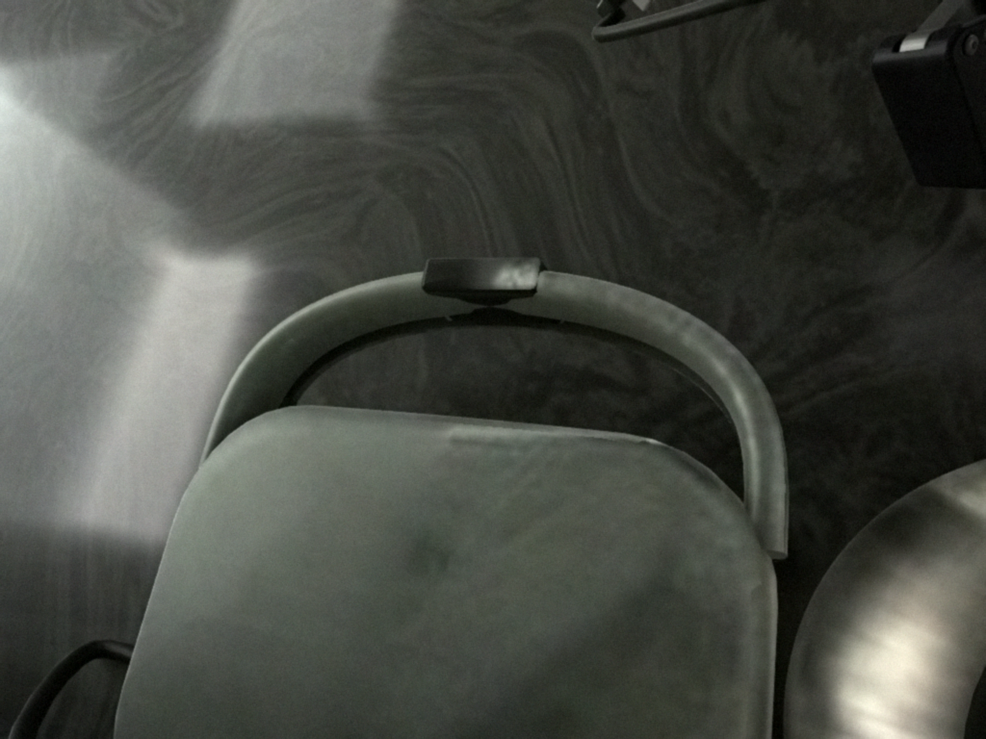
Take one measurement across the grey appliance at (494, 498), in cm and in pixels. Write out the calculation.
True size ≈ 21.4 cm
Endpoints: (182, 498), (788, 498)
Size in the image = 788 - 182 = 606 px
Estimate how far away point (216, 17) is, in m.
0.530
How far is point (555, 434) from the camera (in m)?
0.222
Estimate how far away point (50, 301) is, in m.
0.482
